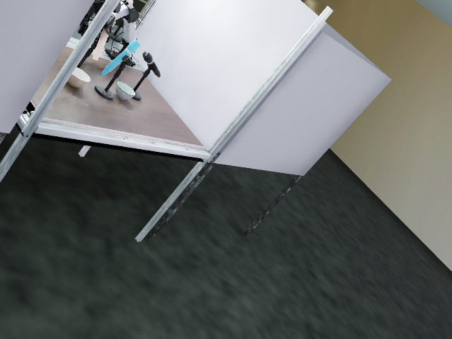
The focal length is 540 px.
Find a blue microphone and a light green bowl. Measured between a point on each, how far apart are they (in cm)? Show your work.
Blue microphone: pixel (129, 51), depth ≈ 258.0 cm
Light green bowl: pixel (121, 87), depth ≈ 282.3 cm
Gap across the image ≈ 16.0 cm
Depth gap = 282.3 − 258.0 = 24.3 cm
Total distance = √(gap across the image² + depth gap²) = √(16.0² + 24.3²) = 29.1 cm
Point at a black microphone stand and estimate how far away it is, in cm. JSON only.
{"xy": [137, 98], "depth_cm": 291.3}
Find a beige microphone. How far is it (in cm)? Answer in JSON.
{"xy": [100, 46], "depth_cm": 255.9}
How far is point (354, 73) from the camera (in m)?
3.431
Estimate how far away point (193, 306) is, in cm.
317.4
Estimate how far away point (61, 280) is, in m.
2.631
